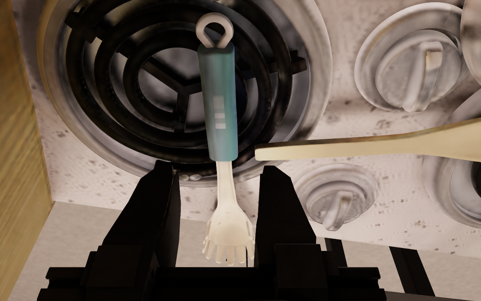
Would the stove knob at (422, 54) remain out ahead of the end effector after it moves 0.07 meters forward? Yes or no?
no
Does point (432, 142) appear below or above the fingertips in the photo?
above
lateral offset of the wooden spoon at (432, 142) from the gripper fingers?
right 0.099 meters
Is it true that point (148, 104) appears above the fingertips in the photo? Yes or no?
yes
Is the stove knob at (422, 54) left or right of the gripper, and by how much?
right 0.084 meters
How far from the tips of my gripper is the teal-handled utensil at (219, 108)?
0.029 meters
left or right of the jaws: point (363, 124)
right
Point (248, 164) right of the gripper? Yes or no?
yes
